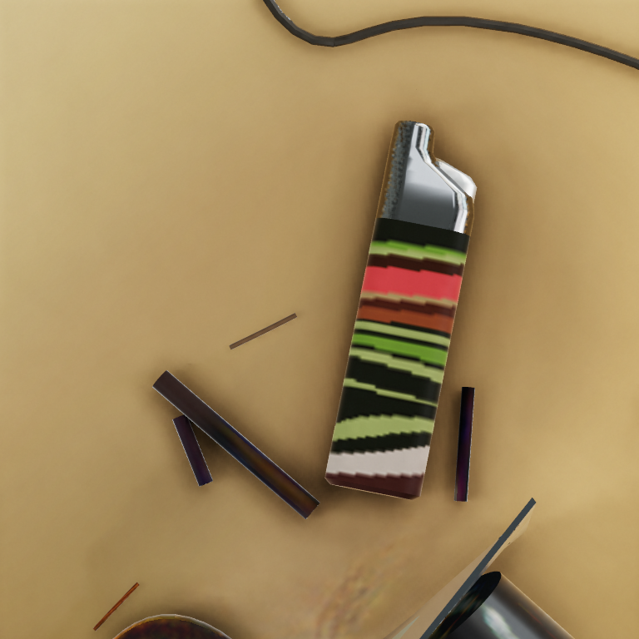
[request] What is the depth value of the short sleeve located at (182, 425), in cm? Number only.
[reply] 59.1
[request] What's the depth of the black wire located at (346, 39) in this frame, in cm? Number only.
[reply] 60.0
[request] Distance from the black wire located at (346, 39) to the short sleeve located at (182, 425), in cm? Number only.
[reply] 10.1
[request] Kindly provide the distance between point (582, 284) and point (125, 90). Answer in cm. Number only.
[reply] 12.0
